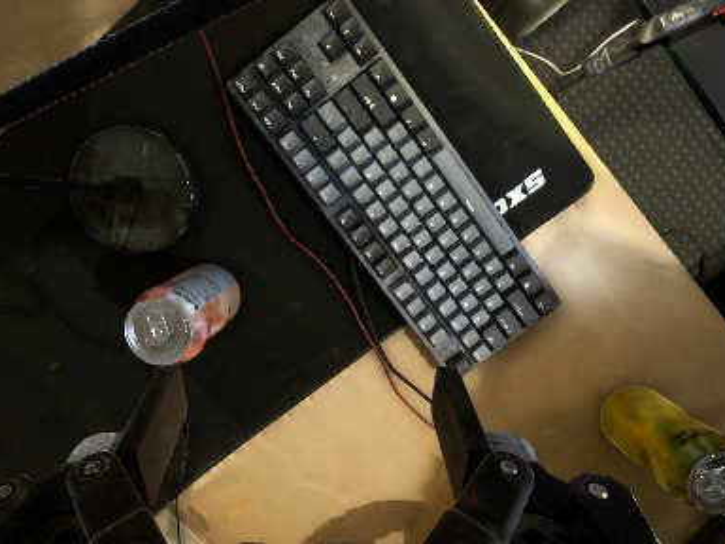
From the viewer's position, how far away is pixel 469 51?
16.39 inches

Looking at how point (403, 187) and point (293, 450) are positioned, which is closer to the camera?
point (403, 187)

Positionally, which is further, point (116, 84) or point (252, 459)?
point (252, 459)

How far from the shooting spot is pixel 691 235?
1255mm

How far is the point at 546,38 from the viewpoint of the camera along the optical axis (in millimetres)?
1149

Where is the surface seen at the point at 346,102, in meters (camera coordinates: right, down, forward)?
(-0.015, -0.150, 0.390)

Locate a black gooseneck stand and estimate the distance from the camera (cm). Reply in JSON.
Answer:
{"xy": [114, 178], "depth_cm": 40.0}

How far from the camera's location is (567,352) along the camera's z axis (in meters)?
0.476

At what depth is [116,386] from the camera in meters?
0.458

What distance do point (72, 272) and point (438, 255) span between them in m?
0.373

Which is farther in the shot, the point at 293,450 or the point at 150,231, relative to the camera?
the point at 293,450

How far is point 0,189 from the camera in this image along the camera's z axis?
41.8 cm

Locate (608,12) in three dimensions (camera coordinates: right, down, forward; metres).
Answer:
(0.604, -0.641, 1.143)

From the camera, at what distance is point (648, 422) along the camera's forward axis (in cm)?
42.1

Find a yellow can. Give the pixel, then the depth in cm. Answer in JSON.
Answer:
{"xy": [690, 448], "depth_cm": 38.1}

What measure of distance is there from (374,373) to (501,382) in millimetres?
134

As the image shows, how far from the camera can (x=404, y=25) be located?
410 mm

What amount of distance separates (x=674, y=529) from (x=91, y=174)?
721 mm

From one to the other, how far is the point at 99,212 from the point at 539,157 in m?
0.425
